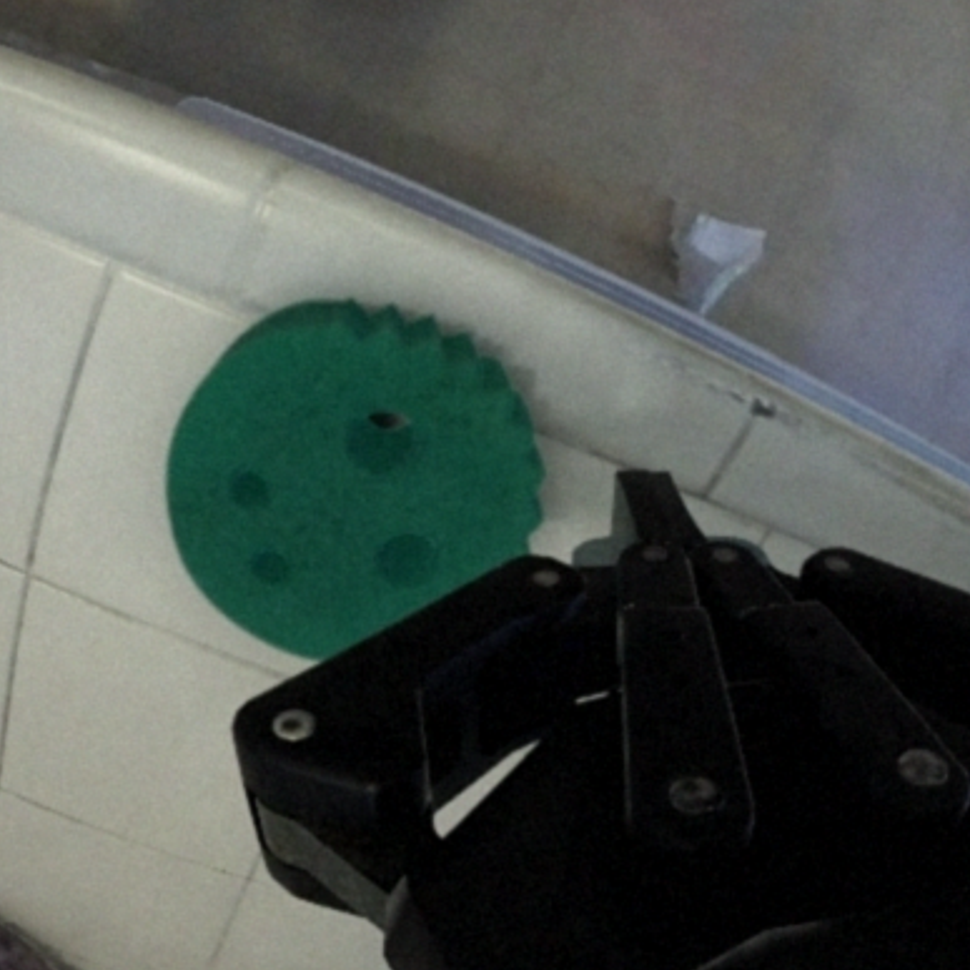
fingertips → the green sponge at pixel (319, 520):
7.9 centimetres
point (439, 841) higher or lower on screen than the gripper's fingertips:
Lower
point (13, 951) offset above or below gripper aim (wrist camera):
25.1 centimetres down
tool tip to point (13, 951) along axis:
2.0 centimetres
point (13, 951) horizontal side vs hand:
Left
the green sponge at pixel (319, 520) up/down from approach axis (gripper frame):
1.2 centimetres down
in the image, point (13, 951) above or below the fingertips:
Below
